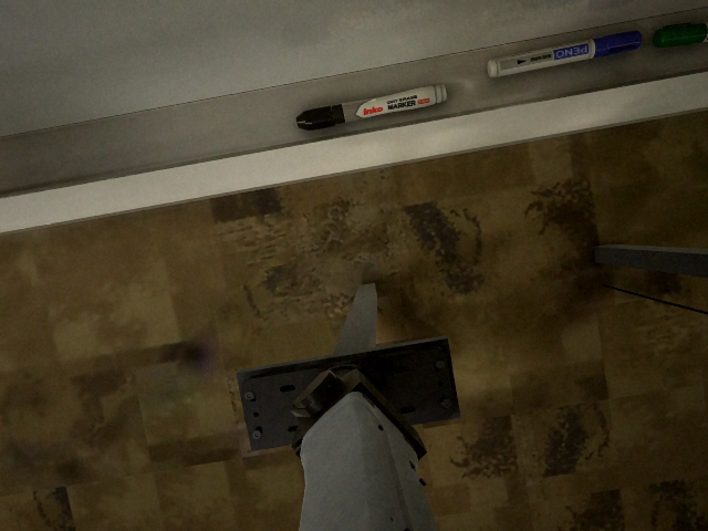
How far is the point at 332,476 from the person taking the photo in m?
0.228

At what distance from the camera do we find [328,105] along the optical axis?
1.405 feet

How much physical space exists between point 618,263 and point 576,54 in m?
0.815

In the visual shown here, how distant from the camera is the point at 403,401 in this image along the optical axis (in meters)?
0.448

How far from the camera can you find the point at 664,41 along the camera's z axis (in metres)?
0.406

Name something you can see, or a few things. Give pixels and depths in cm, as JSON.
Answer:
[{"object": "white marker", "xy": [425, 95], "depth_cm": 41.9}, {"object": "black cap", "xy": [324, 113], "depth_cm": 42.4}]

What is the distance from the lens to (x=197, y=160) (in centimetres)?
44.7

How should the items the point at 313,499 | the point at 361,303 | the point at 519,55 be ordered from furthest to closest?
the point at 361,303 > the point at 519,55 > the point at 313,499

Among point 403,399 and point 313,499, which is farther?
point 403,399

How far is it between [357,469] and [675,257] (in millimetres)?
895

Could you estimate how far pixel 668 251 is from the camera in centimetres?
88.2

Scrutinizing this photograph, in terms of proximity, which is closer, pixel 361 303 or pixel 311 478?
pixel 311 478

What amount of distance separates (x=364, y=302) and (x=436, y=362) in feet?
1.576

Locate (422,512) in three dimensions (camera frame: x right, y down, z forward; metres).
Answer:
(0.029, 0.104, 0.197)

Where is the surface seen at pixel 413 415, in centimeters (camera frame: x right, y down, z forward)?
(5.7, 14.4, 44.8)

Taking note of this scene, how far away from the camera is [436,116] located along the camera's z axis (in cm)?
43.5

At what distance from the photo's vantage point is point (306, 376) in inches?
17.77

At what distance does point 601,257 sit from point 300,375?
994mm
